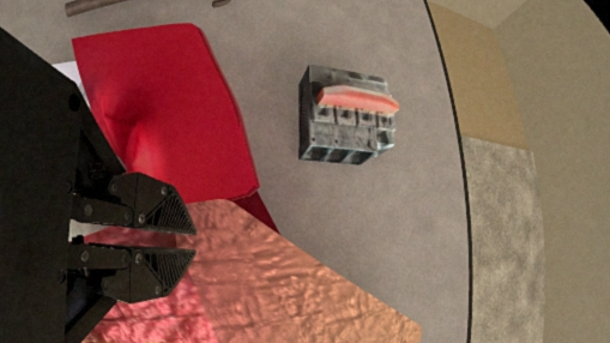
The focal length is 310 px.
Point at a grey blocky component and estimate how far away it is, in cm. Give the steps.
Position in the image: (336, 128)
Edges: (298, 111), (395, 120)
Apparent size = √((395 − 298)² + (120 − 111)²) = 97 px
True size ≈ 11.2 cm
Distance from the camera = focal length × true size / apparent size = 310 × 11.2 / 97 = 35.8 cm
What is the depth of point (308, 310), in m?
0.25
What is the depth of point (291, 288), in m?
0.24
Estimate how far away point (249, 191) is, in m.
0.27
